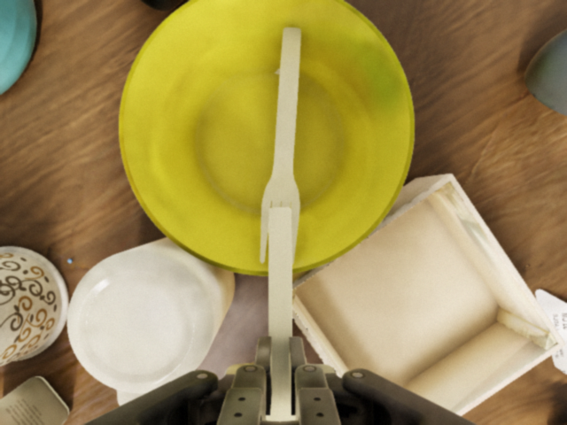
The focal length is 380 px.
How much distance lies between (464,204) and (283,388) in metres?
0.152

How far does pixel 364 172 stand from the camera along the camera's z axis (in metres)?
0.263

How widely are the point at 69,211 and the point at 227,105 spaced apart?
5.76 inches

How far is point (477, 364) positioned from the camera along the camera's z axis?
26.9 centimetres

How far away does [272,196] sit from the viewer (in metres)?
0.250

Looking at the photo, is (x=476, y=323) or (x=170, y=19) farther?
(x=476, y=323)

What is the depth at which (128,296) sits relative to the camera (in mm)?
200

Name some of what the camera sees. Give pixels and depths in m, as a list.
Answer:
- fork (283, 189): 0.248 m

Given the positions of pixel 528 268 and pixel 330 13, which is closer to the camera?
pixel 330 13

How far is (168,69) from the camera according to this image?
0.246 meters

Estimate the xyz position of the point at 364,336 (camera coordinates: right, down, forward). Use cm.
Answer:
(6.3, 9.5, 29.7)

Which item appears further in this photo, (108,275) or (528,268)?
(528,268)

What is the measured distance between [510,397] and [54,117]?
1.371ft

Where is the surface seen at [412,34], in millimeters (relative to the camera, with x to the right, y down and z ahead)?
(98, -136, 293)

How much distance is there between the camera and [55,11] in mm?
290

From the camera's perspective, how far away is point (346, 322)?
29.6cm

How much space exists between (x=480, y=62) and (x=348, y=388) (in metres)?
0.266

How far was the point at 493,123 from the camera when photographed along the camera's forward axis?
0.296m
